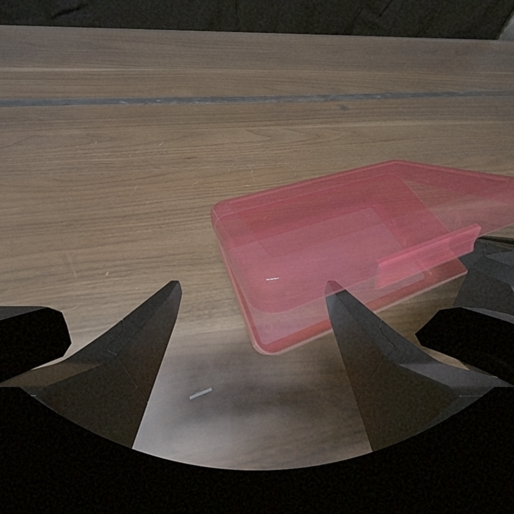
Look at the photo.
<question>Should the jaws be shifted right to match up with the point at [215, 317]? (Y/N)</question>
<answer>N</answer>
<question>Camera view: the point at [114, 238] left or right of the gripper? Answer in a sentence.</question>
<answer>To line up with the point at [114, 238], the gripper must shift left.</answer>
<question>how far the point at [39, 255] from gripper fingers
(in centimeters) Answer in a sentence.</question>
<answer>The separation between the fingertips and the point at [39, 255] measures 22.5 cm.</answer>
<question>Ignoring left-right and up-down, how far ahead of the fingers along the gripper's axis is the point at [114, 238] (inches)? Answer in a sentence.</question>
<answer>Looking down the gripper's axis, the fingertips are behind the point at [114, 238] by 4.0 in.</answer>
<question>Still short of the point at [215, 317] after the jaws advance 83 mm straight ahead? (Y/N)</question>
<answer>N</answer>
